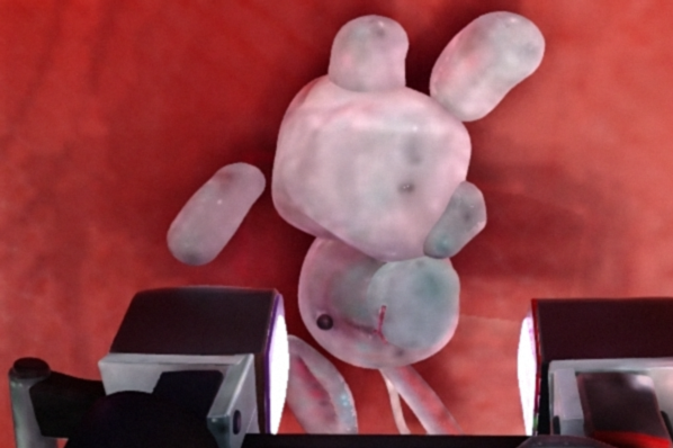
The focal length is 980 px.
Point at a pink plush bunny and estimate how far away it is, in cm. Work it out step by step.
Pixel: (369, 130)
Edges: (271, 184), (482, 228)
Apparent size = √((482 - 271)² + (228 - 184)²) = 216 px
Actual size ≈ 4.3 cm
Depth = focal length · actual size / apparent size = 980 · 4.3 / 216 = 19.5 cm
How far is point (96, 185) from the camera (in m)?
0.220
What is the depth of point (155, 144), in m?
0.217
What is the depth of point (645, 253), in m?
0.228
